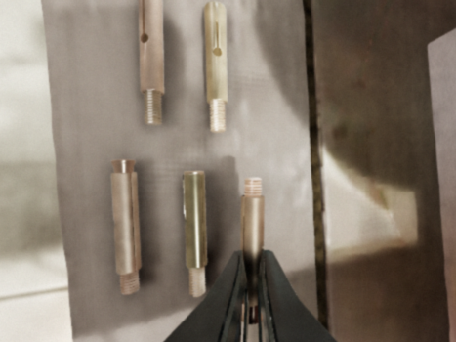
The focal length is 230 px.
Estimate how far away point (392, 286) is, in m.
0.15
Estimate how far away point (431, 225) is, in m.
0.16
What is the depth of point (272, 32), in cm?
12.6
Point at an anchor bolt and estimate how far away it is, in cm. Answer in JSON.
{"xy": [150, 36], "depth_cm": 10.2}
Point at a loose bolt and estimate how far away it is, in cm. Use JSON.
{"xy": [193, 181], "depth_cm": 10.8}
